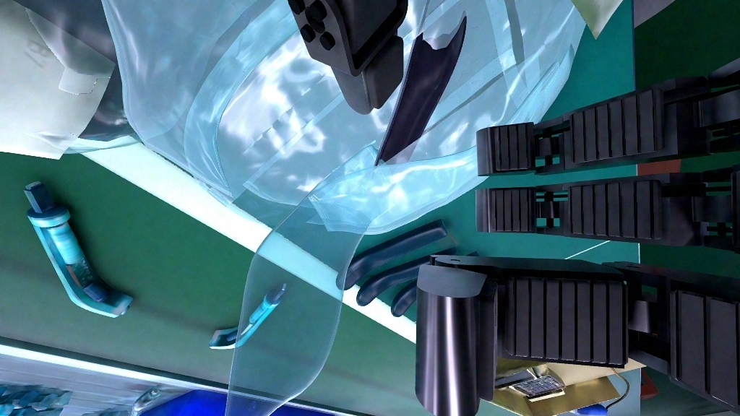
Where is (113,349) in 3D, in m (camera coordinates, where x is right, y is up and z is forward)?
(-0.409, -0.226, 0.366)

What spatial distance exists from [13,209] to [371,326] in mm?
407

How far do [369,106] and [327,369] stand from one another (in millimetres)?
553

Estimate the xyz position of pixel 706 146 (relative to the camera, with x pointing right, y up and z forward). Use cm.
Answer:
(10.8, 2.0, 7.4)

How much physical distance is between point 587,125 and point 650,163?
816 millimetres

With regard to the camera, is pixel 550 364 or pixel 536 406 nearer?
pixel 550 364

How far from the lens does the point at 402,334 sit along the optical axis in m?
0.384

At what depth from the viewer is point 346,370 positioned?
495mm

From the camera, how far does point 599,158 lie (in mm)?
89

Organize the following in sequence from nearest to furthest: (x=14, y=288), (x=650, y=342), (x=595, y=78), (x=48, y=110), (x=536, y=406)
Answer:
(x=650, y=342) < (x=48, y=110) < (x=595, y=78) < (x=14, y=288) < (x=536, y=406)

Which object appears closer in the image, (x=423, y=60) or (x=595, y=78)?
(x=423, y=60)

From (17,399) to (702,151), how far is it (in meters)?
0.836

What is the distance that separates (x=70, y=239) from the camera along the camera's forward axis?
208 millimetres

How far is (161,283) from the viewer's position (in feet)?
0.896

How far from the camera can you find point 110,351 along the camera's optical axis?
1.208 ft

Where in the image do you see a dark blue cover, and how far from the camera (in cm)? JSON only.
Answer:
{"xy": [390, 276], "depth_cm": 26.6}

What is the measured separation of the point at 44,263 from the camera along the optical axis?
24.1 centimetres

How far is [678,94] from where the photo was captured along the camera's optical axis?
0.259 feet
